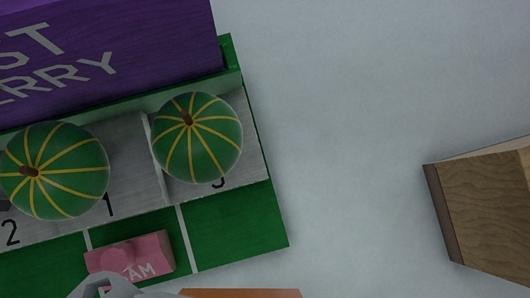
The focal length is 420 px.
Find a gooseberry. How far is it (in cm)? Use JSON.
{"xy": [181, 149], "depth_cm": 16.4}
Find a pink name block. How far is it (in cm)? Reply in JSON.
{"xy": [142, 259], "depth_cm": 22.4}
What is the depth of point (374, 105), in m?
0.262
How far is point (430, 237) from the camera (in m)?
0.261
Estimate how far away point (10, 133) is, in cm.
19.7
